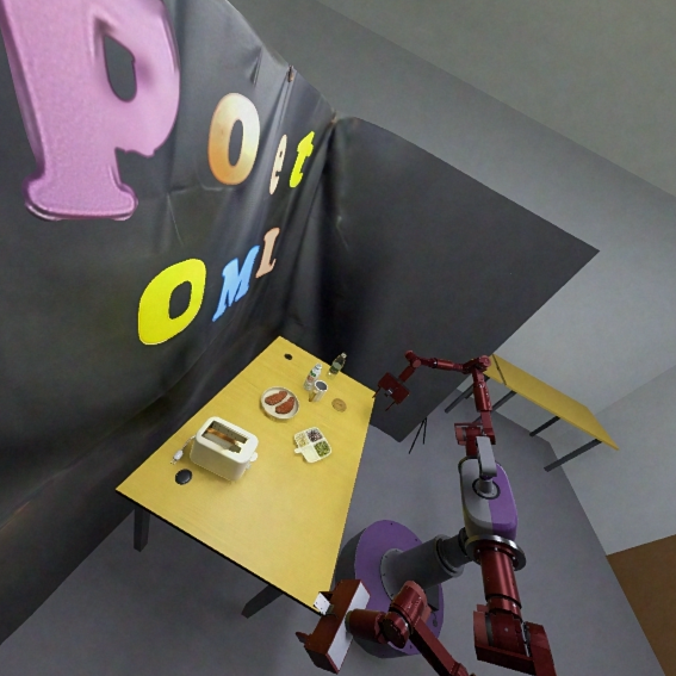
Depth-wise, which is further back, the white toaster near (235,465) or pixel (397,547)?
pixel (397,547)

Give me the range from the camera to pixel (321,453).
129.8 centimetres

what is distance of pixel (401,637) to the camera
48.4 centimetres

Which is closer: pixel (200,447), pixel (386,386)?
pixel (200,447)

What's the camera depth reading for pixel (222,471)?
100.0 centimetres

